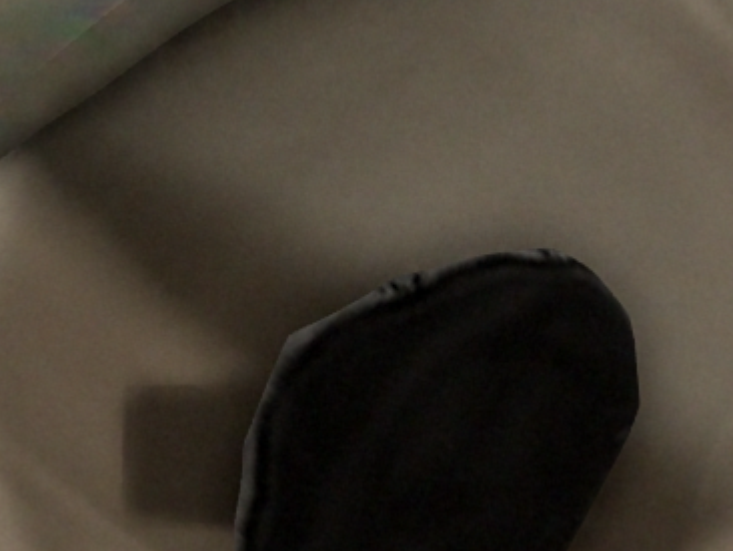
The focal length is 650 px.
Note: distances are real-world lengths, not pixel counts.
how far the point at <551, 79> from the point at <243, 239>
In the real scene, the point at <551, 79> and the point at <243, 239> are separated by 3.0 inches, point to point.
The point at <539, 389> and the point at <551, 79>: which of them is farther from the lens?
Between the point at <539, 389> and the point at <551, 79>, the object deeper in the scene is the point at <551, 79>.
What's the range from the camera to the point at <243, 239>?
In camera coordinates, the point at <243, 239> has a depth of 5.5 inches.
which is deeper the point at <27, 13> or the point at <725, 131>
Ranking the point at <27, 13> and the point at <725, 131> by depth, the farther comes out as the point at <725, 131>.
